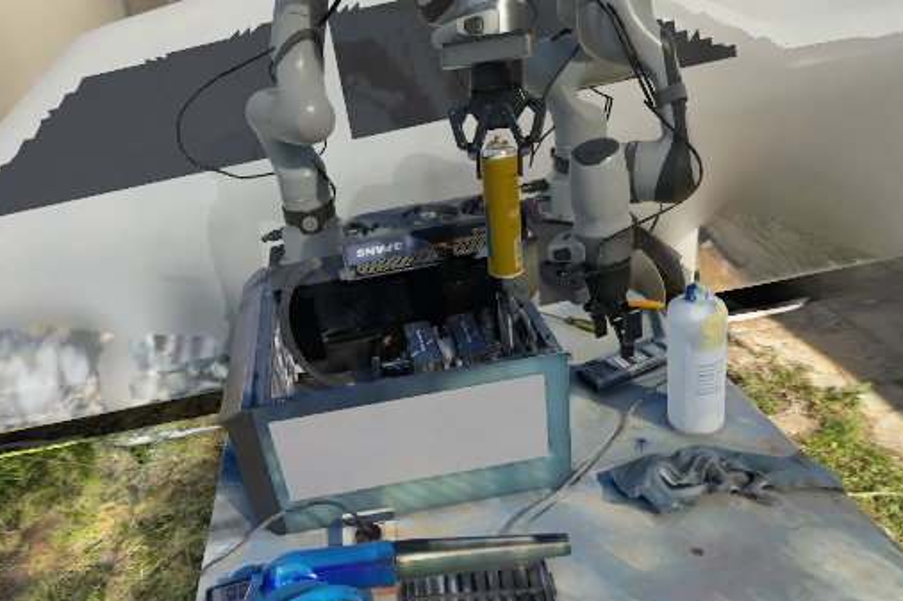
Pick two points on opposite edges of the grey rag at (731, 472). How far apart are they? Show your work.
Physical size: about 26.5 cm
Opposite edges: (619, 486), (820, 461)
Size in the image = sqrt((820 - 619)^2 + (486 - 461)^2) = 203 px
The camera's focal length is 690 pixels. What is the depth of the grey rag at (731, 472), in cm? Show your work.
Distance = focal length * physical size / size in the image = 690 * 26.5 / 203 = 90.1 cm
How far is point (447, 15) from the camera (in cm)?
102.1
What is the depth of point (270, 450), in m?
0.964
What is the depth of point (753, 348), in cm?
239.9
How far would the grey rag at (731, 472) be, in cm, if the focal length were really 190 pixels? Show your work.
Distance = focal length * physical size / size in the image = 190 * 26.5 / 203 = 24.8 cm
